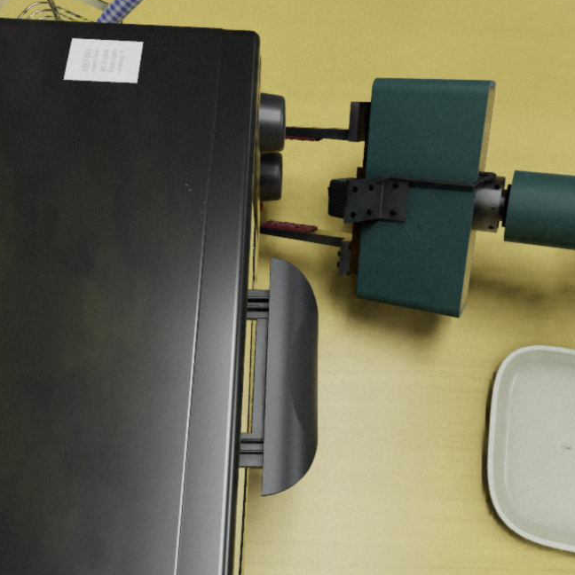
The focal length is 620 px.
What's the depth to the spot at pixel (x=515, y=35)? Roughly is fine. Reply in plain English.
The depth is 0.62 metres.
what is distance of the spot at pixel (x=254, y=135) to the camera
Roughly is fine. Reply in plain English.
0.34 metres from the camera.
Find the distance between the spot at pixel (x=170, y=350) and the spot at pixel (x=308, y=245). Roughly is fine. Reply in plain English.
Around 0.26 metres, point to point.
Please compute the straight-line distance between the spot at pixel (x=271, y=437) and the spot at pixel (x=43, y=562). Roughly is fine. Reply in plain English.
It comes to 0.11 metres.
